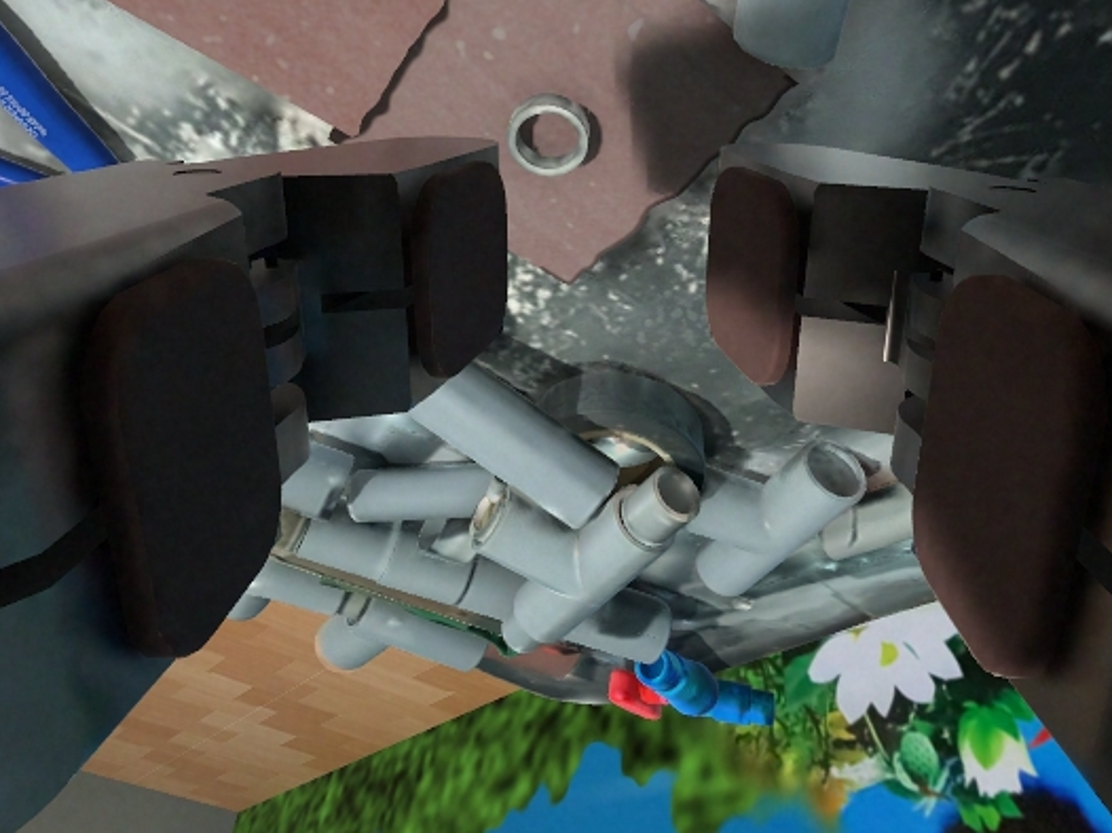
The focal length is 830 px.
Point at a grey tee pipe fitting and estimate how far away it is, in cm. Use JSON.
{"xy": [554, 601], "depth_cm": 30.7}
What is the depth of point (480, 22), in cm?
19.5
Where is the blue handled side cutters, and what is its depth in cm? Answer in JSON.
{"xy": [66, 130], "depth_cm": 21.6}
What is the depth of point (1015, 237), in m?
0.069
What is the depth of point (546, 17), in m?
0.193
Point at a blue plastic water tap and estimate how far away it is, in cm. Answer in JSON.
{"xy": [635, 690], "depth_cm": 43.3}
